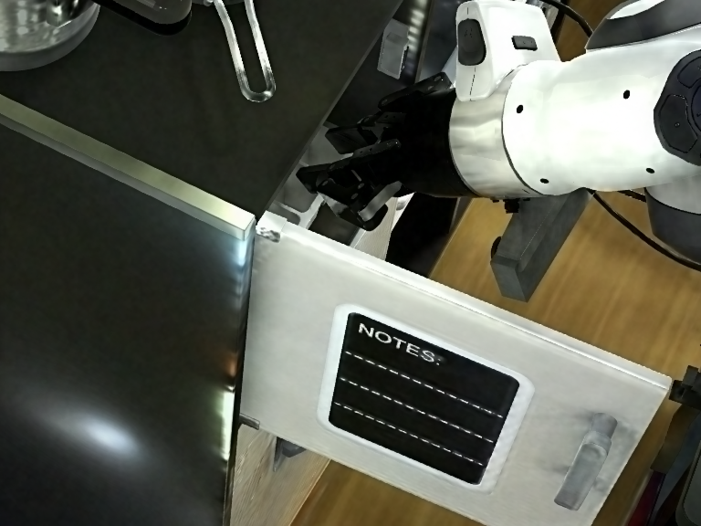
### Any idea how far the white door at (395, 357) is from the spot at pixel (322, 328) in cm? Number only.
5.1

### Say the depth of the white door at (395, 357). [cm] Number only.
106.2

### Which is further off, the spot at pixel (633, 104) or the spot at pixel (261, 351)?
spot at pixel (261, 351)

### Find the real distance, not the image one, between the spot at pixel (526, 246) and the spot at pixel (633, 104). [cm] Number only.
17.3

### How far is the spot at pixel (635, 172) from where the picture was taken in cm? Number only.
97.5

### How far is the spot at pixel (566, 115) from where the picture was taken in cm? Number only.
98.9

### Report the depth value at the spot at pixel (526, 246). [cm] Number only.
109.9

